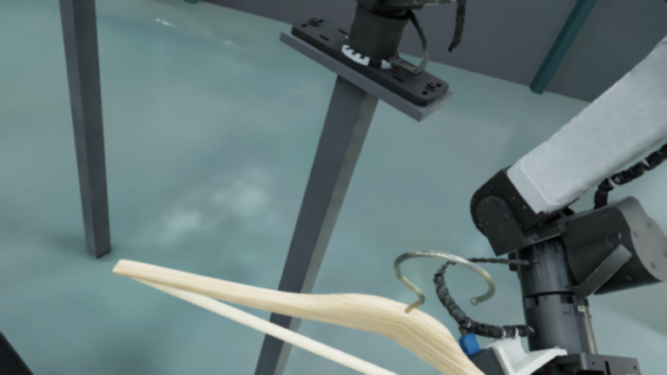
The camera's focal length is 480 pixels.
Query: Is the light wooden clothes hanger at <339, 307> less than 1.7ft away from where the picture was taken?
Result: yes
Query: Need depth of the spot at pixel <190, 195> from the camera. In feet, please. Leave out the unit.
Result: 5.3
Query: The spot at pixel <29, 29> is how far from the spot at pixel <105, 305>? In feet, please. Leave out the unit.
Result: 5.1
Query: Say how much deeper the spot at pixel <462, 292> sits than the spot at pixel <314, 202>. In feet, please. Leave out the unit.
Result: 2.8
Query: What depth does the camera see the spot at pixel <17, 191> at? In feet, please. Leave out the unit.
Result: 4.7
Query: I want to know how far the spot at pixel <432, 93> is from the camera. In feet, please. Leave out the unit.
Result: 1.8
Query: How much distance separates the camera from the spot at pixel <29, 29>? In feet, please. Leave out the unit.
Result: 7.0
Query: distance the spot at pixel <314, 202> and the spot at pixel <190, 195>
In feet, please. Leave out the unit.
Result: 3.3
